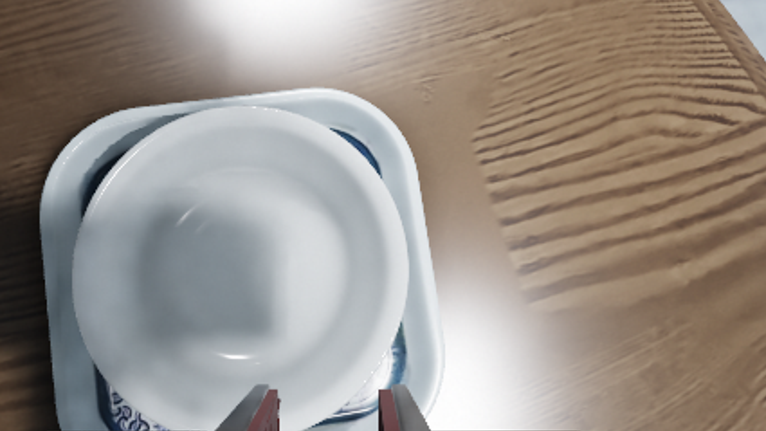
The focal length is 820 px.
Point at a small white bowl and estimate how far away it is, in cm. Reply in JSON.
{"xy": [305, 264], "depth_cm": 33.9}
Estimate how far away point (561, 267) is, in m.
0.367
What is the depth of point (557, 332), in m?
0.362
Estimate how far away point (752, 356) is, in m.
0.373
